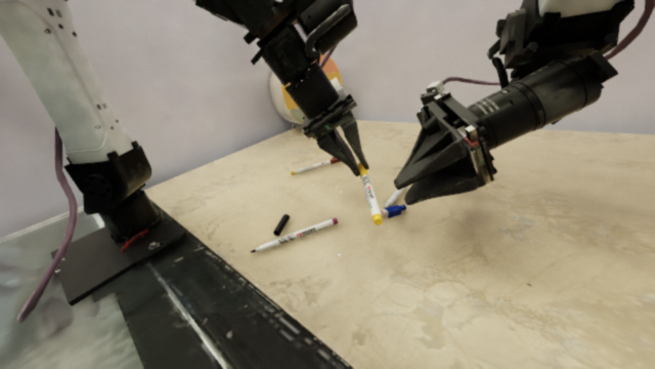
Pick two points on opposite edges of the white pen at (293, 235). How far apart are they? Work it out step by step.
Actual size ≈ 13.5 cm
Edge pixels: (250, 251), (337, 220)
Size in the image = √((337 − 250)² + (251 − 220)²) = 92 px
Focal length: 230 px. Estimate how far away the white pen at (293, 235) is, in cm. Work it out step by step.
Depth = focal length × actual size / size in the image = 230 × 13.5 / 92 = 33.8 cm
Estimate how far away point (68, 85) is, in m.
0.28
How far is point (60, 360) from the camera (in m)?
0.23
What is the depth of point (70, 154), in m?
0.31
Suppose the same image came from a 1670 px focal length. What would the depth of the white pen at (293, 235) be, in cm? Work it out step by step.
Depth = focal length × actual size / size in the image = 1670 × 13.5 / 92 = 245.1 cm
